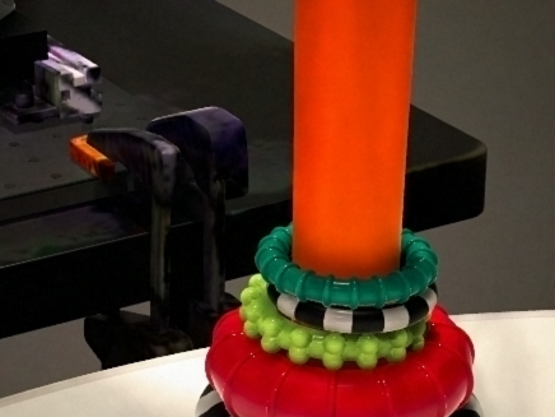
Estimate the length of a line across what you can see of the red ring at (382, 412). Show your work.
Actual size ≈ 9.3 cm
Edge pixels: (207, 379), (473, 375)
Size in pixels = √((473 - 207)² + (379 - 375)²) = 266 px
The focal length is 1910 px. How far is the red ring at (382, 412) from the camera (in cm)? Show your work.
Depth = focal length × actual size / size in pixels = 1910 × 9.3 / 266 = 66.8 cm
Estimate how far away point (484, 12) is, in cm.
200.8
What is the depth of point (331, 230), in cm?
64.1
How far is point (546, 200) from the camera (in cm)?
207.0
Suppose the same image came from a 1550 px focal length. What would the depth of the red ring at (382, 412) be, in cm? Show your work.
Depth = focal length × actual size / size in pixels = 1550 × 9.3 / 266 = 54.2 cm
